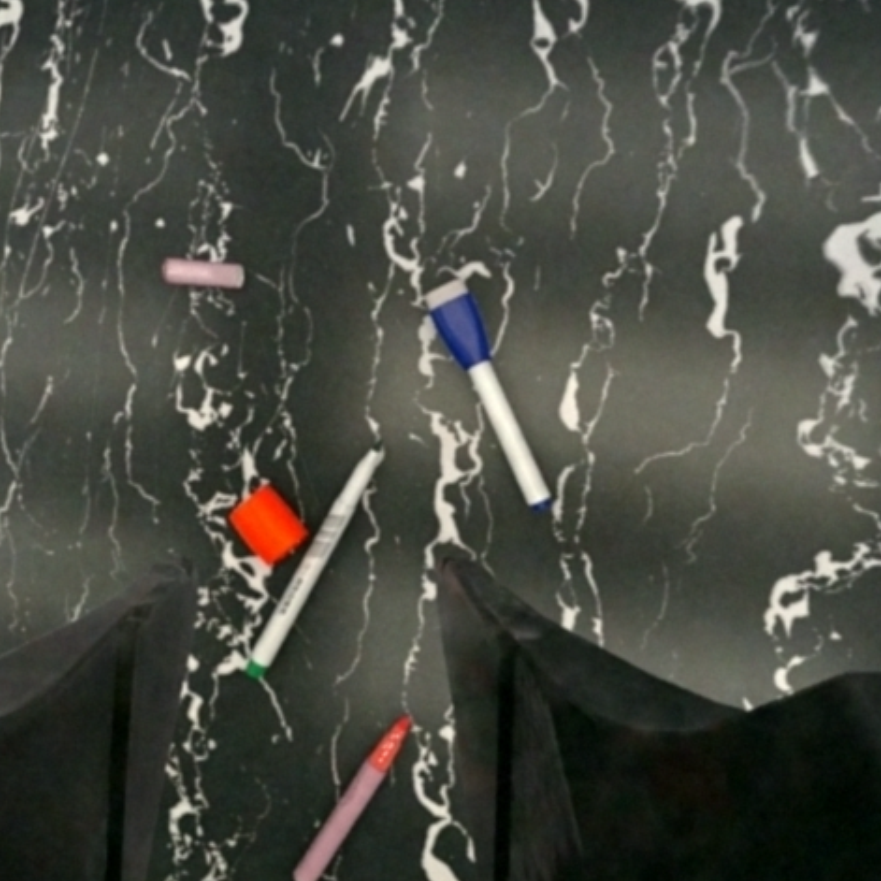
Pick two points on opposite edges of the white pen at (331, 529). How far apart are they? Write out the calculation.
True size ≈ 13.4 cm
Edges: (251, 674), (381, 439)
Size in the image = √((381 - 251)² + (674 - 439)²) = 269 px
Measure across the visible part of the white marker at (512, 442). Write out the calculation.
True size ≈ 7.2 cm
Edges: (477, 364), (543, 508)
Size in the image = √((543 - 477)² + (508 - 364)²) = 158 px
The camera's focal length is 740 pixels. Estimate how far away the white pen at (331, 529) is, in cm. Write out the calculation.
Distance from the camera = focal length × true size / size in the image = 740 × 13.4 / 269 = 36.9 cm
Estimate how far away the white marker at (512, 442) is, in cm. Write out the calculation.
Distance from the camera = focal length × true size / size in the image = 740 × 7.2 / 158 = 33.7 cm
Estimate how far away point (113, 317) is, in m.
0.394
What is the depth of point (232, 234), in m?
0.377
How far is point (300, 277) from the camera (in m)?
0.370
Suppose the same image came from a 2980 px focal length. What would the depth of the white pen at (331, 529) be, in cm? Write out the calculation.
Distance from the camera = focal length × true size / size in the image = 2980 × 13.4 / 269 = 148.4 cm
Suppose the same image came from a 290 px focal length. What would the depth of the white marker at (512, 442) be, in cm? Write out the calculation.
Distance from the camera = focal length × true size / size in the image = 290 × 7.2 / 158 = 13.2 cm
